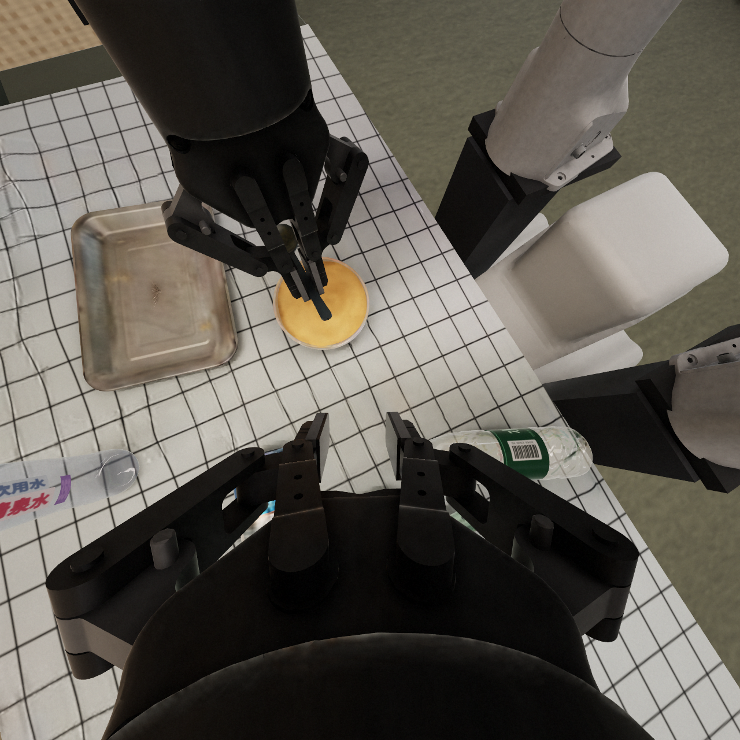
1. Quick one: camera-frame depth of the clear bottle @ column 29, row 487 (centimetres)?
Around 20.3 cm.
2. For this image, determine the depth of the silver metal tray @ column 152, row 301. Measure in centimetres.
Around 35.1 cm.
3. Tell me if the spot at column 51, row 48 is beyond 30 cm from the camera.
Yes.
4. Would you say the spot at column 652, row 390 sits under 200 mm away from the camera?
No.
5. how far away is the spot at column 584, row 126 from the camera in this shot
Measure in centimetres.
Around 34.3 cm.
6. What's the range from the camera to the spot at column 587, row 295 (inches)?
Around 17.1 in.
